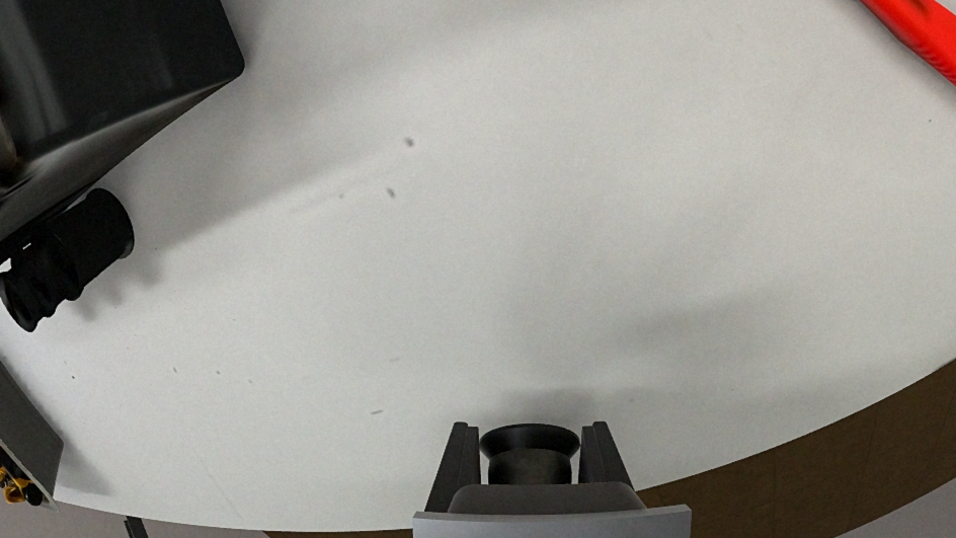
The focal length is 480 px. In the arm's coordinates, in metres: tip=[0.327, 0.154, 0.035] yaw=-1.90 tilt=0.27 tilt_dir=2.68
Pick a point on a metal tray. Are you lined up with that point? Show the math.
Metal tray: pixel (42, 467)
Where the gripper would land: (531, 385)
Error right in the picture ≈ -0.355 m
Error up in the picture ≈ -0.129 m
Picture right, in the arm's axes = (cos(yaw), sin(yaw)) = (cos(-1.90), sin(-1.90)) = (-0.323, -0.946)
Picture up, in the arm's axes = (-sin(yaw), cos(yaw)) = (0.946, -0.323)
Move = error right × picture right + error up × picture up = -0.355 × (-0.323, -0.946) + (-0.129) × (0.946, -0.323) = (-0.007, 0.377) m
New position = tip + move = (0.327, 0.154) + (-0.007, 0.377) = (0.320, 0.531) m
Distance to move = √((-0.007)² + 0.377²) = 0.377 m
Lined up (within 0.02 m)? 0.377 ≥ 0.02, so no
